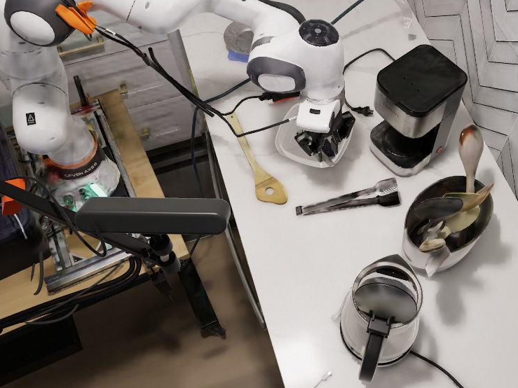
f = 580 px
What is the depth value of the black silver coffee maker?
1183mm
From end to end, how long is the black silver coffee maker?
303mm
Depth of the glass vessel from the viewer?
982mm
